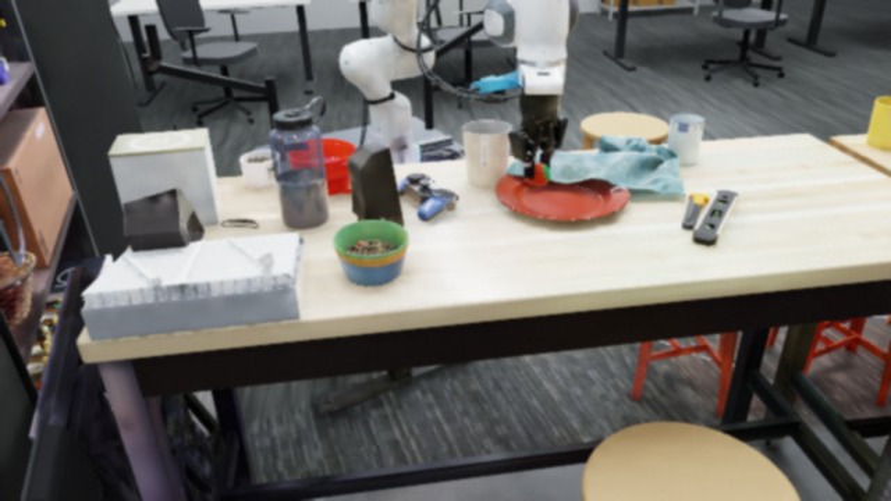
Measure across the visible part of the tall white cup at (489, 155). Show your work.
Physical size ~ 8.9 cm
Edges: (464, 155), (509, 155)
Size in the image = 509 - 464 = 45 px
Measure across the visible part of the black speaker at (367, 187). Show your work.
Physical size ~ 8.2 cm
Edges: (351, 190), (396, 182)
Size in the image = sqrt((396 - 351)**2 + (190 - 182)**2) = 46 px
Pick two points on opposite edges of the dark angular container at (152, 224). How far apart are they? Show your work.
Physical size ~ 9.3 cm
Edges: (154, 193), (169, 249)
Size in the image = sqrt((169 - 154)**2 + (249 - 193)**2) = 58 px
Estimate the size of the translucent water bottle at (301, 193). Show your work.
Physical size ~ 18.2 cm
Edges: (294, 130), (306, 229)
Size in the image = sqrt((306 - 294)**2 + (229 - 130)**2) = 100 px
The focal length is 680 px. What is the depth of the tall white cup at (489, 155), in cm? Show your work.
Depth = focal length * physical size / size in the image = 680 * 8.9 / 45 = 134.5 cm
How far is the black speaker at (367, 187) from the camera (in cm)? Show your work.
Depth = focal length * physical size / size in the image = 680 * 8.2 / 46 = 121.2 cm
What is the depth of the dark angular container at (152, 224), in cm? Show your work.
Depth = focal length * physical size / size in the image = 680 * 9.3 / 58 = 109.0 cm
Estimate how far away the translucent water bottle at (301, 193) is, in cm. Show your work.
Depth = focal length * physical size / size in the image = 680 * 18.2 / 100 = 123.8 cm
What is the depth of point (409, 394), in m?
2.314
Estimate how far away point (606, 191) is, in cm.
134.1
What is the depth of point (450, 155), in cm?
200.6
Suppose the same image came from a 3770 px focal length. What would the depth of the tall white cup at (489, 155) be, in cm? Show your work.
Depth = focal length * physical size / size in the image = 3770 * 8.9 / 45 = 745.6 cm
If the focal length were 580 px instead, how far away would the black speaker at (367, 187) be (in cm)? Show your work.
Depth = focal length * physical size / size in the image = 580 * 8.2 / 46 = 103.4 cm
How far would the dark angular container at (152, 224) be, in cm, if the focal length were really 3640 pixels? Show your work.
Depth = focal length * physical size / size in the image = 3640 * 9.3 / 58 = 583.7 cm
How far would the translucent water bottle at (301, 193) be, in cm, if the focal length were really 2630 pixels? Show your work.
Depth = focal length * physical size / size in the image = 2630 * 18.2 / 100 = 478.7 cm
